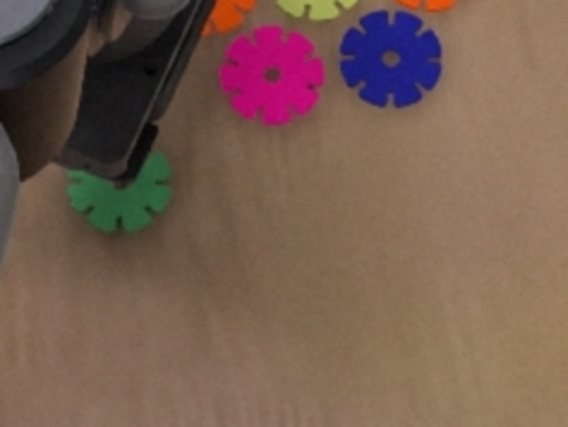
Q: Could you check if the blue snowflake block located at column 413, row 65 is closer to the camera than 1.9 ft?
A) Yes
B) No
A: B
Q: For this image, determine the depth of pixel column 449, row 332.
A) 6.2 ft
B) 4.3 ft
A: B
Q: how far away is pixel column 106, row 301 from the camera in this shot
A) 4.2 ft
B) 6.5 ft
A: A
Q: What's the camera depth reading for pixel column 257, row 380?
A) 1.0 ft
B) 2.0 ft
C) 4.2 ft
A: C
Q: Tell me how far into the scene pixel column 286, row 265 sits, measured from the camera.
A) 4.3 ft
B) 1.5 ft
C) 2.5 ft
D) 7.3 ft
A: A
